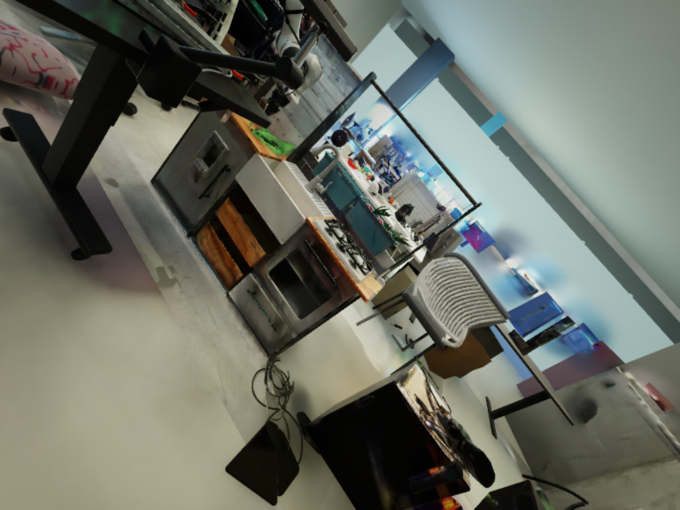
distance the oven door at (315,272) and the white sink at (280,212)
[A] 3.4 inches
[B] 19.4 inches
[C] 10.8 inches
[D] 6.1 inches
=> C
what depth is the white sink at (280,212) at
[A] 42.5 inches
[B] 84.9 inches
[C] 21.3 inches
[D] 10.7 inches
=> A
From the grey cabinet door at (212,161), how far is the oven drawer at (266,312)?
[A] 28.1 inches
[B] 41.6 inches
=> A
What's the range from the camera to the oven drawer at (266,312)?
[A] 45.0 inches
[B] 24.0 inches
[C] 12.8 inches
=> A
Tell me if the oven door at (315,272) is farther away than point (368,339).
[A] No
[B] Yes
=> A
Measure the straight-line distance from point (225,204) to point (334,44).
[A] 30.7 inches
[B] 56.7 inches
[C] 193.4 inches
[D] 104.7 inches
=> A
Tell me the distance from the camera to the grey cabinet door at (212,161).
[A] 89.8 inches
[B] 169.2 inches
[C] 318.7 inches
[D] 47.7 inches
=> D
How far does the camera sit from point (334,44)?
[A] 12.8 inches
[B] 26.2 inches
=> B
